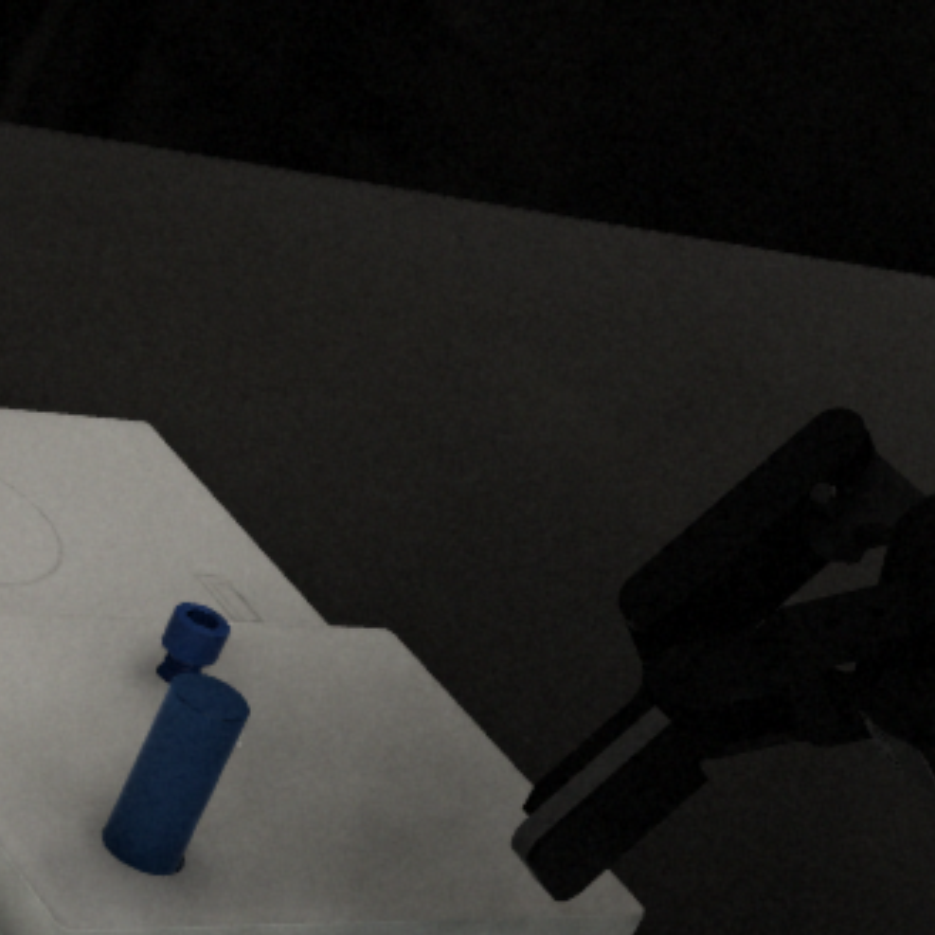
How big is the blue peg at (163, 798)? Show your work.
Physical span ≈ 3.9 cm
Edge pixels: (132, 866), (218, 679)
Span in the image = sqrt((218 - 132)^2 + (866 - 679)^2) = 206 px
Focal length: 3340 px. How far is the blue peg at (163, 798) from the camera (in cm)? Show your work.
Depth = focal length * physical span / span in the image = 3340 * 3.9 / 206 = 63.2 cm
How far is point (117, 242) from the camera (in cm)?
96.8
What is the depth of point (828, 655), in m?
0.61
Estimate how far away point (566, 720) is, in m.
0.82
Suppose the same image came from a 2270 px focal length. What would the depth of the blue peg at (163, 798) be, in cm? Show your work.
Depth = focal length * physical span / span in the image = 2270 * 3.9 / 206 = 43.0 cm
